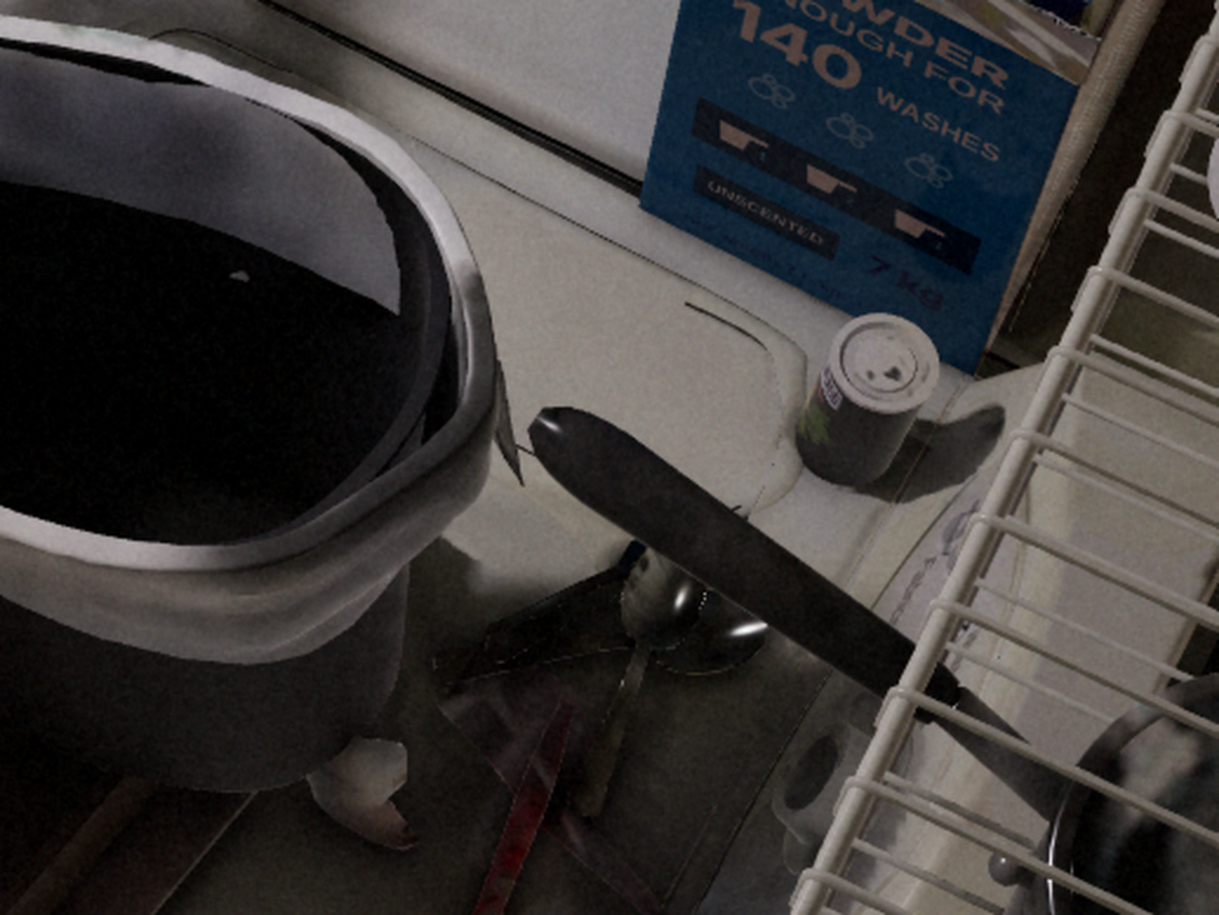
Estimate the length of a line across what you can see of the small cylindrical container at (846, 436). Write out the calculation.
True size ≈ 4.2 cm
Opposite edges: (817, 376), (912, 423)
Size in pixels = √((912 − 817)² + (423 − 376)²) = 106 px
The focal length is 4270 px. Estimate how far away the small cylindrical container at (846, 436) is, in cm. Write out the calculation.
Depth = focal length × true size / size in pixels = 4270 × 4.2 / 106 = 169.2 cm
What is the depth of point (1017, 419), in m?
1.717
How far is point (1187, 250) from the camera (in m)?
1.743
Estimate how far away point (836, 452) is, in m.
1.731
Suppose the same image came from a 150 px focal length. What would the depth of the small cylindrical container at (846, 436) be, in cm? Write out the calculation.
Depth = focal length × true size / size in pixels = 150 × 4.2 / 106 = 5.9 cm
